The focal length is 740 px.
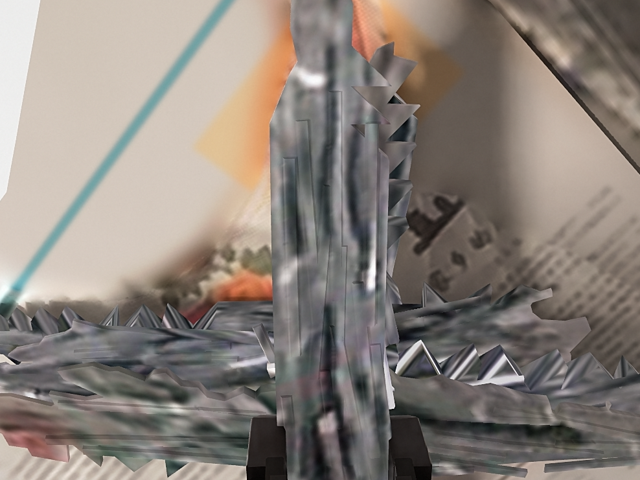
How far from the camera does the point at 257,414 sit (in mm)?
189

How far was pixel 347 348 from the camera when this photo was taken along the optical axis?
0.163m

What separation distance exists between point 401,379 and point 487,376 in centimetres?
2.5

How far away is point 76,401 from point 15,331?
3.1cm

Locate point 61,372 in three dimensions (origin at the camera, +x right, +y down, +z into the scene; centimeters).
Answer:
(-6.5, 3.3, 18.5)

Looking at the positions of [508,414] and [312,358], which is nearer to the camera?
[312,358]

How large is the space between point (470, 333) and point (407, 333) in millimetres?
20

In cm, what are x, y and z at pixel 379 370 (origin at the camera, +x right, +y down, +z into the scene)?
(1.3, 2.9, 16.3)

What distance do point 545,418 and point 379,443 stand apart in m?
0.052

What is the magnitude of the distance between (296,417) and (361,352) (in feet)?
0.076

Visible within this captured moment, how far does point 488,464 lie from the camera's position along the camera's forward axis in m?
0.198

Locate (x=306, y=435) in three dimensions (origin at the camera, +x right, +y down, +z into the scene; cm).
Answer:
(-0.3, 4.5, 17.0)

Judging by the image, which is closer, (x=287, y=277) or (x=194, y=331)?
(x=287, y=277)

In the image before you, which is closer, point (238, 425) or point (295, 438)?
point (295, 438)

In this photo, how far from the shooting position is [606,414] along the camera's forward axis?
197 mm

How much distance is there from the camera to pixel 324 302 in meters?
0.159

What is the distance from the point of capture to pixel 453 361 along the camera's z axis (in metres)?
0.204

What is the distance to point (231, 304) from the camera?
0.210 m

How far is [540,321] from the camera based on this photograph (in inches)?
8.57

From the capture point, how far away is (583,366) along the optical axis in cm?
20.4

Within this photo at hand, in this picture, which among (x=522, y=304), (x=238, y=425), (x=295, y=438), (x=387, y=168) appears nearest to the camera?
(x=387, y=168)

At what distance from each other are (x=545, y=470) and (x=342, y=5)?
136mm

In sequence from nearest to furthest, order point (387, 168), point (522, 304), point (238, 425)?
1. point (387, 168)
2. point (238, 425)
3. point (522, 304)
